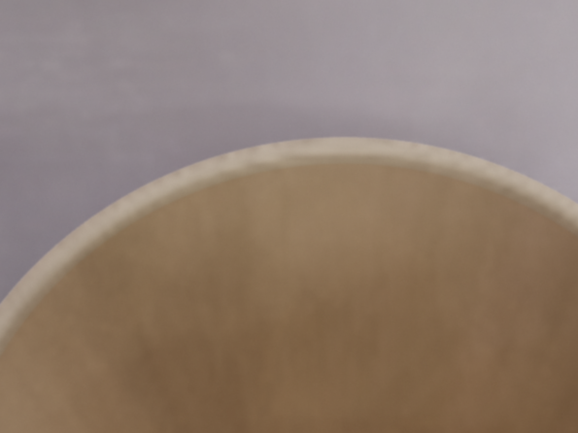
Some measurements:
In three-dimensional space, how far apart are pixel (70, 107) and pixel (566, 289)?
92 millimetres
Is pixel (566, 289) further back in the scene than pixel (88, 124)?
no
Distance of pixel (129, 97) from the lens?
188 millimetres
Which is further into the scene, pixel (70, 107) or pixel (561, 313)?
pixel (70, 107)
